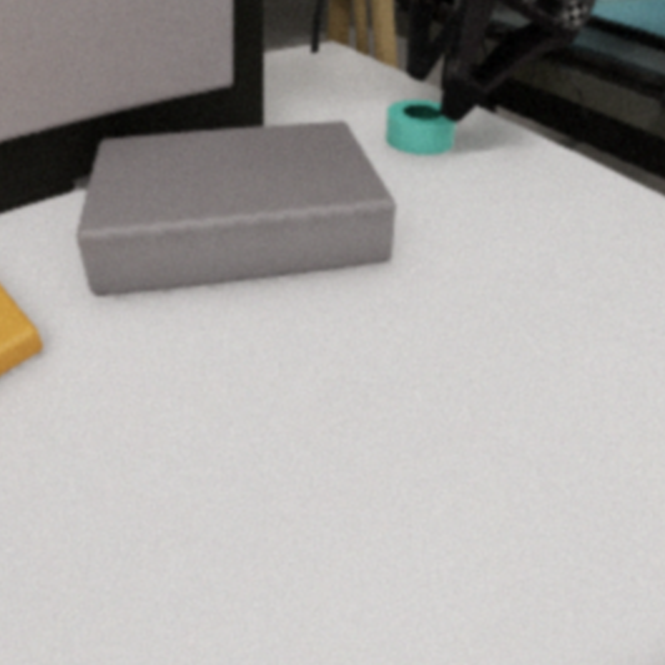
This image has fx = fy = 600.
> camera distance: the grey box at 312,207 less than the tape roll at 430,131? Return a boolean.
True
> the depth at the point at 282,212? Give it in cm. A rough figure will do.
23cm from the camera.
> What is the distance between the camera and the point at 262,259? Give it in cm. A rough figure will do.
Looks like 24cm.
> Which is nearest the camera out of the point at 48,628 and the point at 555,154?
The point at 48,628 is nearer.
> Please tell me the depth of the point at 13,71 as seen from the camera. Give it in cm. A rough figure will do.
Roughly 22cm from the viewpoint.
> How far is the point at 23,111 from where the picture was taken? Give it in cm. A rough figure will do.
24cm from the camera.
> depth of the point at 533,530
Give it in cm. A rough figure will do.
I'd say 16cm.
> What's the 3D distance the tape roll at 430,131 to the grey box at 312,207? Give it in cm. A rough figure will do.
Approximately 13cm.
